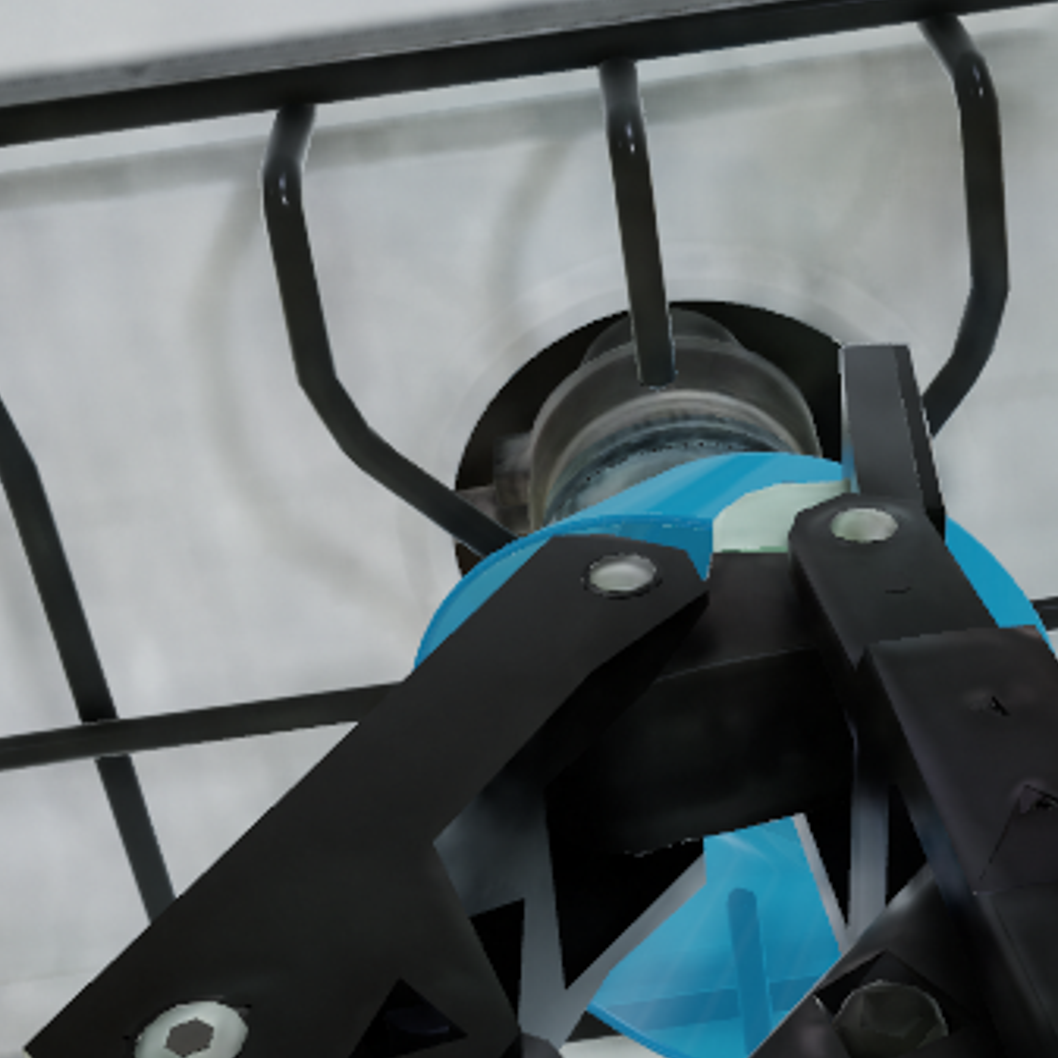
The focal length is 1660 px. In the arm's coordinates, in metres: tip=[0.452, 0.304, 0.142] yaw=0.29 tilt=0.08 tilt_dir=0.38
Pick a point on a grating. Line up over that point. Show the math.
Grating: at (287, 224)
Going straight down, the gripper lands at: (834, 66)
Offset right in the image ~ -0.097 m
Offset up in the image ~ -0.008 m
Image right, in the arm's axes = (cos(yaw), sin(yaw)) = (cos(0.29), sin(0.29)) = (0.958, 0.286)
Image up, in the arm's axes = (-sin(yaw), cos(yaw)) = (-0.286, 0.958)
Move = offset right * image right + offset up * image up = -0.097 * (0.958, 0.286) + (-0.008) * (-0.286, 0.958) = (-0.091, -0.035) m
Target = tip + move = (0.452, 0.304) + (-0.091, -0.035) = (0.361, 0.269) m
Length of the move = sqrt((-0.091)**2 + (-0.035)**2) = 0.097 m
Lined up already (within 0.02 m)? 0.097 >= 0.02, so no
